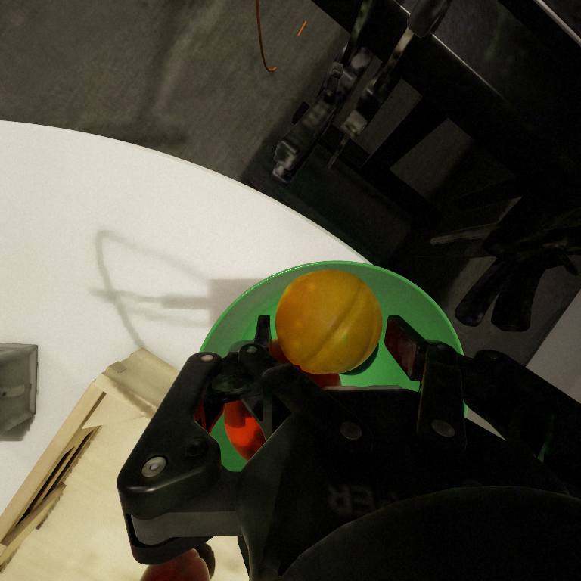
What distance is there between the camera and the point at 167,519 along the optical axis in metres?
0.063

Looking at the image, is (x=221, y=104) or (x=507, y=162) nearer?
(x=507, y=162)

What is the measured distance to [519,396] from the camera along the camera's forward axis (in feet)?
0.324

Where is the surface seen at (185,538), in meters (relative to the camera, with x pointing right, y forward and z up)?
(-0.027, 0.068, -0.064)

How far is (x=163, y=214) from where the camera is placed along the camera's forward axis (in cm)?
20.6

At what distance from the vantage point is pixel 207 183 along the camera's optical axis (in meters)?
0.207

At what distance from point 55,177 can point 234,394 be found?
217 millimetres

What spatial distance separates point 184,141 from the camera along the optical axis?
2.944 ft

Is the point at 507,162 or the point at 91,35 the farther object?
the point at 91,35

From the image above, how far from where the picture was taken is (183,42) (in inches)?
34.44

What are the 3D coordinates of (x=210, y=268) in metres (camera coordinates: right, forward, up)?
(-0.064, 0.212, 0.017)

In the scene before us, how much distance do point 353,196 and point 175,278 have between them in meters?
0.876

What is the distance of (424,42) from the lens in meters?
0.169

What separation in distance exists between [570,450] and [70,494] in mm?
311

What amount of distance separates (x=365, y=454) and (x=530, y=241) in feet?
0.961

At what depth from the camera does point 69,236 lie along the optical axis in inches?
7.96

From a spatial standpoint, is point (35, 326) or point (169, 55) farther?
point (169, 55)
